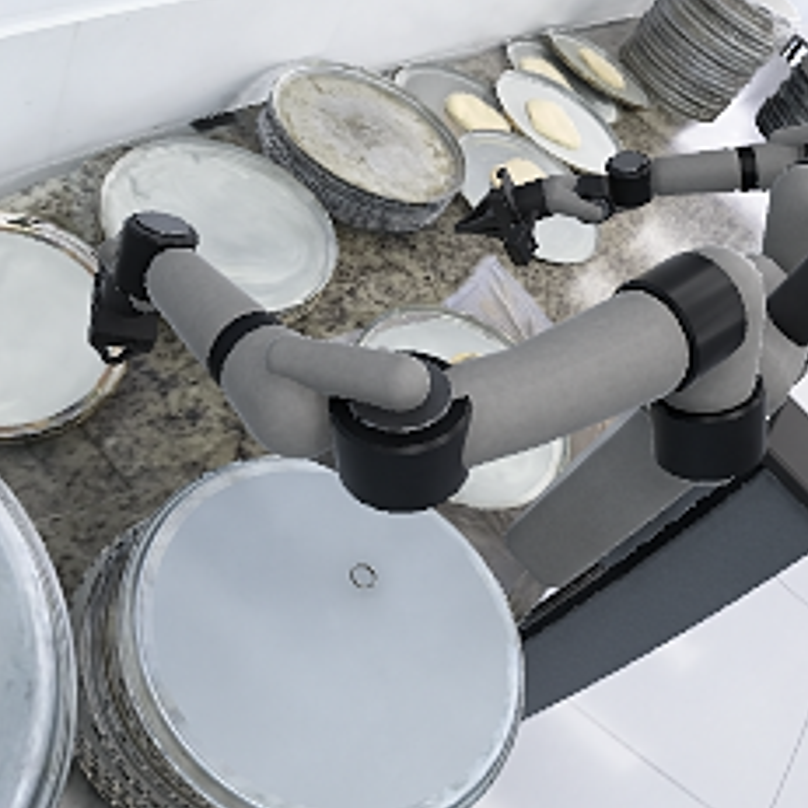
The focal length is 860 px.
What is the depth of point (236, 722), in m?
0.570
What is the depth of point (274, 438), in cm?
52.8
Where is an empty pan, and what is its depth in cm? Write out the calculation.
Location: (414, 152)
Edges: (273, 84), (465, 180)
Size in the image = sqrt((465 - 273)^2 + (180 - 84)^2) = 215 px
Actual size ≈ 36.9 cm
Distance from the camera = focal length * actual size / size in the image = 860 * 36.9 / 215 = 147.6 cm
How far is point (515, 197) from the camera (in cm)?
115.4
